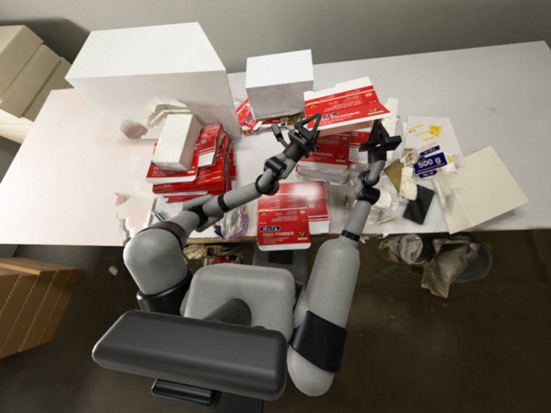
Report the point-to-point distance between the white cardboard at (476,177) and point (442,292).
Approximately 743 mm.
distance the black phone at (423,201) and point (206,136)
Approximately 1023 mm.
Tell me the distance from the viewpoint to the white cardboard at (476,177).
Approximately 656 mm.
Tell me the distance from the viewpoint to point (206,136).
Approximately 744 mm.
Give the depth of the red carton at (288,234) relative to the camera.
Approximately 714 mm.
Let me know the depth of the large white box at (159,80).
Approximately 653 mm.
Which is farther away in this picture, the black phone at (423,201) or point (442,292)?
Point (442,292).
